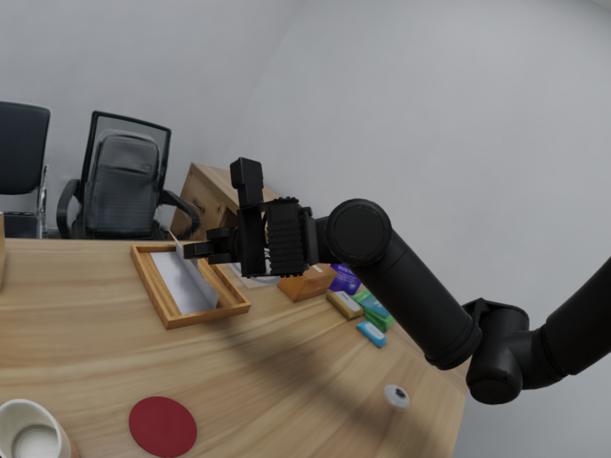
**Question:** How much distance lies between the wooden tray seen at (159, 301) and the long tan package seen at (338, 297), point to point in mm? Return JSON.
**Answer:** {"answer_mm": 475}

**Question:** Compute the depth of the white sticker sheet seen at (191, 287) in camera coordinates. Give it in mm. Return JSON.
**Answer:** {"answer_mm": 514}

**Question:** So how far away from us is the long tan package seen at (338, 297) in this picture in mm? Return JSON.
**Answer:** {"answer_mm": 739}

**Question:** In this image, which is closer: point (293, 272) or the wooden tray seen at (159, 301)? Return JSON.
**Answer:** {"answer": "point (293, 272)"}

